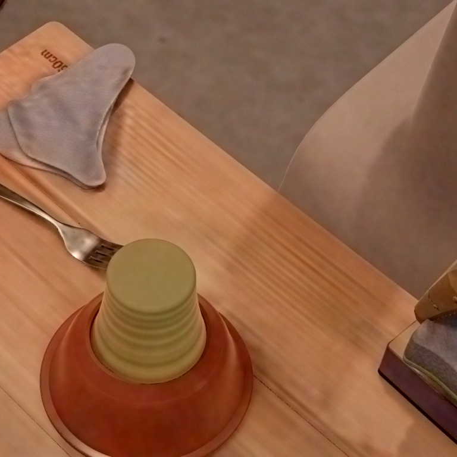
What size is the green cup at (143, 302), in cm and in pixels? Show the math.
Actual size ≈ 10.4 cm
Opposite edges: (133, 241), (158, 383)
Apparent size = √((158 - 133)² + (383 - 241)²) = 144 px
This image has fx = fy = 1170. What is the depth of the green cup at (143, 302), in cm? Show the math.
Depth = focal length · actual size / apparent size = 1170 · 10.4 / 144 = 84.5 cm
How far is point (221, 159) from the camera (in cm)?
103.1
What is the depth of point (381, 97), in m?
1.291
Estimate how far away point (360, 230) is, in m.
1.259
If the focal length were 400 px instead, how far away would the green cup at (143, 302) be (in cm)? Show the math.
Depth = focal length · actual size / apparent size = 400 · 10.4 / 144 = 28.9 cm
